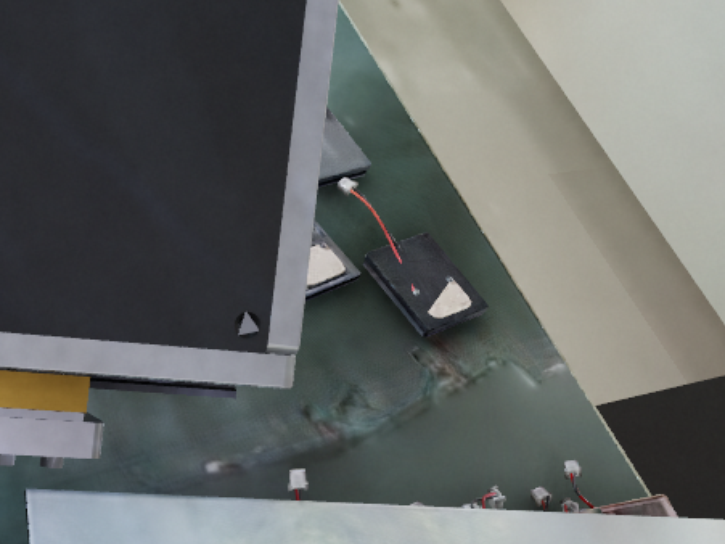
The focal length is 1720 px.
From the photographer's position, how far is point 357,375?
0.48 meters

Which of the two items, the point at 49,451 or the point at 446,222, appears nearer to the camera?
the point at 49,451

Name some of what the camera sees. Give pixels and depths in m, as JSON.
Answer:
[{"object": "black rectangular slab", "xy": [431, 276], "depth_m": 0.508}]

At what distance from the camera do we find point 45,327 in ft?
0.93

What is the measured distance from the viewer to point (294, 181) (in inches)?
11.71

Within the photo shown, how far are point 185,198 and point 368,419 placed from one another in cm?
19.0

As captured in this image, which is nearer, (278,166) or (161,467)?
(278,166)

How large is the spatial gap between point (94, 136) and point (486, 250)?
263mm

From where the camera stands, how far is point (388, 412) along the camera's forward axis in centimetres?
47.4

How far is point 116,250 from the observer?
11.29 inches

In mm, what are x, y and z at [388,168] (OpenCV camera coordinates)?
(8, -33, 542)

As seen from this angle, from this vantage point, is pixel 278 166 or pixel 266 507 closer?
pixel 278 166

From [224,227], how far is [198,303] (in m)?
0.01

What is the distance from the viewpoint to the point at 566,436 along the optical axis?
1.619 ft

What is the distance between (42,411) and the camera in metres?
0.29

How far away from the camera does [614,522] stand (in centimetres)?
43.6

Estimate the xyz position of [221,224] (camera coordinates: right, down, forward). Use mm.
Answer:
(-24, -8, 293)

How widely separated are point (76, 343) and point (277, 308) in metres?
0.04
